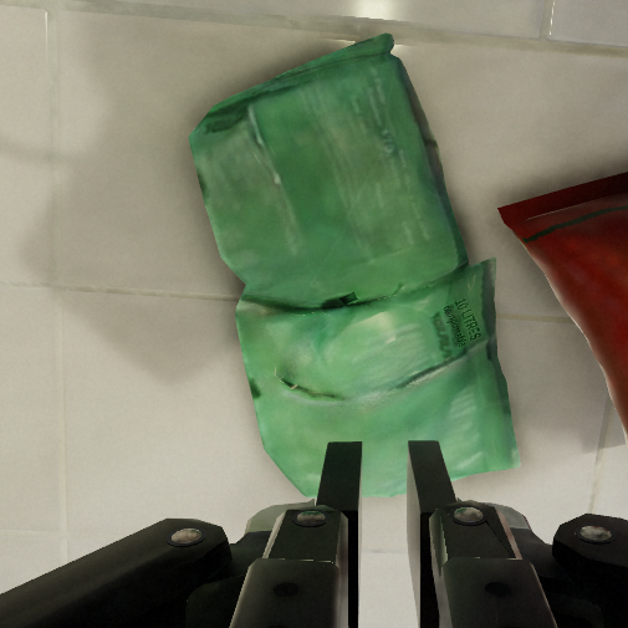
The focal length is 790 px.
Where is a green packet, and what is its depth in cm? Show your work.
Pixel: (356, 305)
Edges: (238, 301), (464, 247)
Span in the image = sqrt((464 - 238)**2 + (301 - 247)**2) = 232 px
Actual span ~ 8.7 cm
Depth = focal length * actual span / span in the image = 790 * 8.7 / 232 = 29.6 cm
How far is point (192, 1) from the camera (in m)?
0.275
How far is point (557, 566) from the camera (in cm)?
11.8
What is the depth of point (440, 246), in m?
0.292
